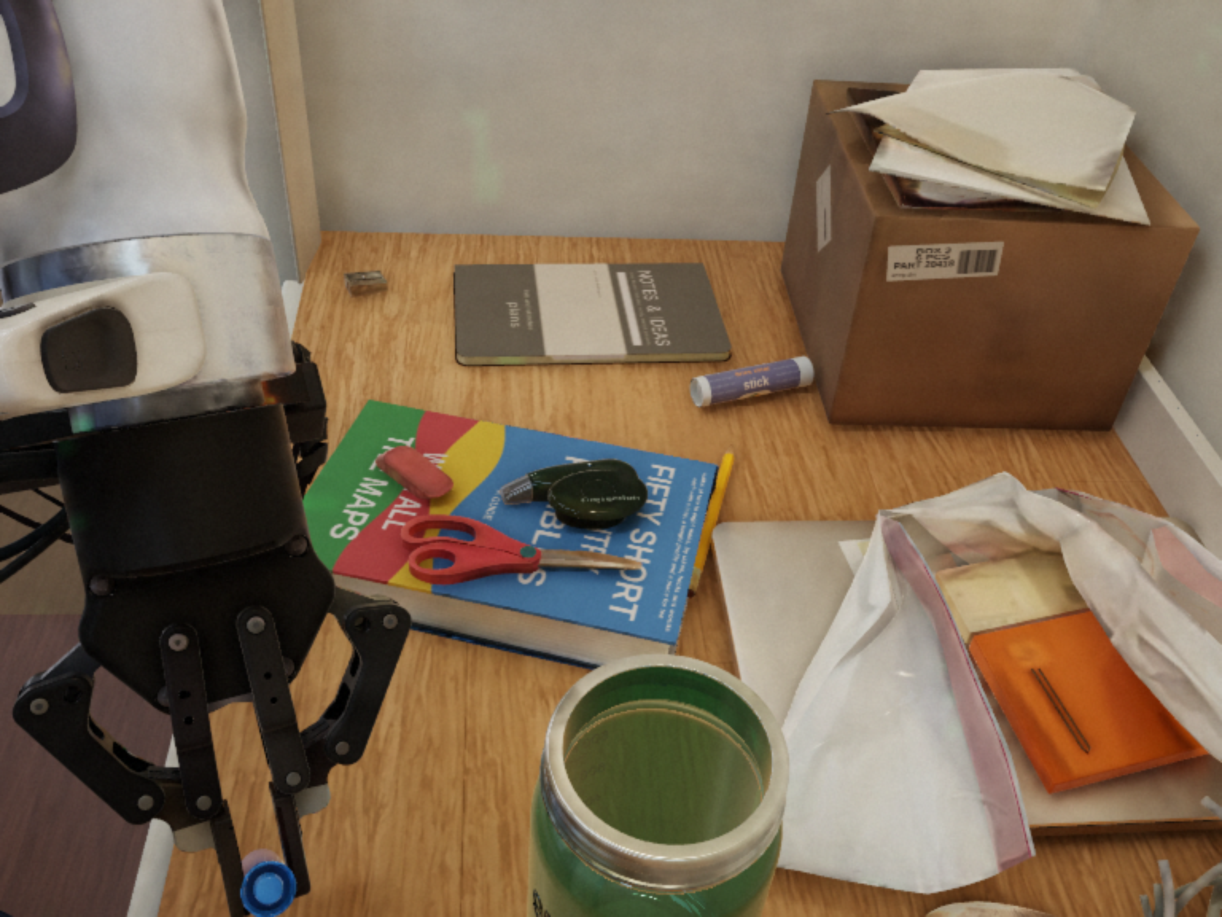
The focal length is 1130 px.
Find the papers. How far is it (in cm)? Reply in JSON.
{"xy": [947, 113], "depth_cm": 74.3}
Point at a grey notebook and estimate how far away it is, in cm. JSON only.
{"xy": [670, 308], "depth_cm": 89.6}
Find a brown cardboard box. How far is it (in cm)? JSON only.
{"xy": [1025, 301], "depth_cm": 74.4}
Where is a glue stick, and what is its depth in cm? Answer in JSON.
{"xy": [774, 373], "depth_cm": 82.0}
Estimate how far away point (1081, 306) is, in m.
0.749
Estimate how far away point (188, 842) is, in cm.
38.8
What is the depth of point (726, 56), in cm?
89.2
